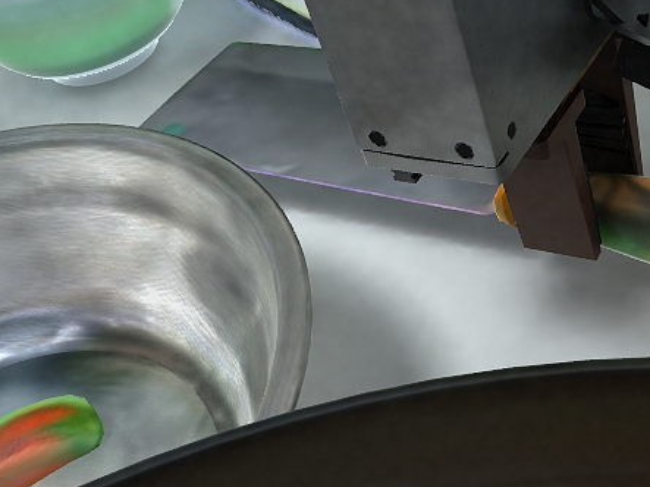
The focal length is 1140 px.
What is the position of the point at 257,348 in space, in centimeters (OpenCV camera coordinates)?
(-2.0, 3.1, 34.2)

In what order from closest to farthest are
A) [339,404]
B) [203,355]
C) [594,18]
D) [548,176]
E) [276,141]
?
[339,404], [594,18], [548,176], [203,355], [276,141]

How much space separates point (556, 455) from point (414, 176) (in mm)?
150

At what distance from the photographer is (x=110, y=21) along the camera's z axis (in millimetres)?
527

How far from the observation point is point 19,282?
40.7 centimetres

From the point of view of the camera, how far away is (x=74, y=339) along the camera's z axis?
40.8 centimetres

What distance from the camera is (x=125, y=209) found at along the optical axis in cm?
38.4

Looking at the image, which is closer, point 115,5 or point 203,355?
point 203,355

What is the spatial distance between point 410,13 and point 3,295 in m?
0.208

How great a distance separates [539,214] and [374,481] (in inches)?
8.12

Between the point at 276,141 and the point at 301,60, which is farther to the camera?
the point at 301,60

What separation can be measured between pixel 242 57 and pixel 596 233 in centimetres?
21.0

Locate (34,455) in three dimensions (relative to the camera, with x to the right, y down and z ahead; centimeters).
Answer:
(-9.1, 6.6, 36.5)

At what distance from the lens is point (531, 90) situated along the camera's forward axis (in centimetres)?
29.2

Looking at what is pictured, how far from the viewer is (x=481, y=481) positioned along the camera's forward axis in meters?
0.171

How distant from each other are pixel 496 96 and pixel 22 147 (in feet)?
0.589

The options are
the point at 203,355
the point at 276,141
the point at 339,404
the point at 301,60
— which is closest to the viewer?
the point at 339,404

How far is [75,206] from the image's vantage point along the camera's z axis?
39.2 centimetres

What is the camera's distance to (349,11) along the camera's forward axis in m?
0.275

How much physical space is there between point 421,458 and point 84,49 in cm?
40.3

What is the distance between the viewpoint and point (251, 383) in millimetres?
352

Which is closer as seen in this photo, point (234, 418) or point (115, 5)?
point (234, 418)

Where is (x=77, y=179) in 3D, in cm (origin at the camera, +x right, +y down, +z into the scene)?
(-8.3, -2.1, 38.8)
